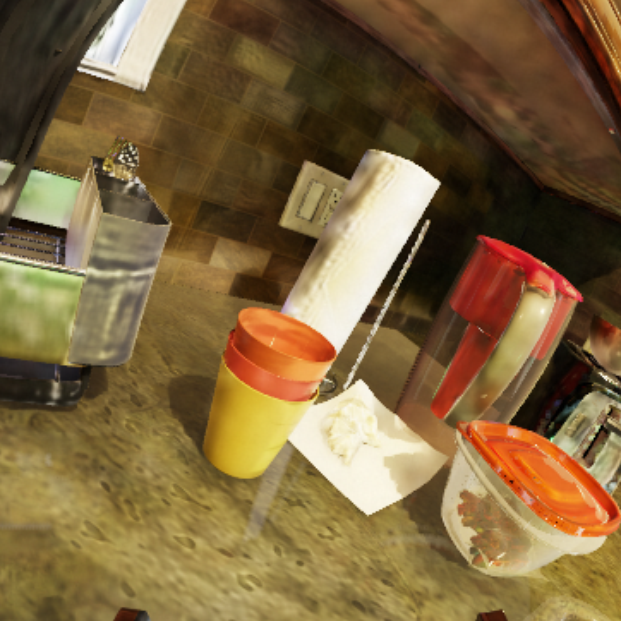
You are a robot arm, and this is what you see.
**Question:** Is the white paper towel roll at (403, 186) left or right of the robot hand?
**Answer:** right

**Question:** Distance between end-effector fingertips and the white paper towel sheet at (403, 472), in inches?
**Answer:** 13.5 inches

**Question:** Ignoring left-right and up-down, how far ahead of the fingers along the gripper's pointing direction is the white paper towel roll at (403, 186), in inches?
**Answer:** 13.9 inches

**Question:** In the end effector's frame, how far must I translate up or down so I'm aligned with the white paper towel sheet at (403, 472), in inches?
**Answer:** down 5.1 inches

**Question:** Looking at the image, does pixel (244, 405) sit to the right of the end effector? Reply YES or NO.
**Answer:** NO

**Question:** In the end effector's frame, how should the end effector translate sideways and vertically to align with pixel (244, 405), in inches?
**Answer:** left 1.8 inches / down 0.4 inches

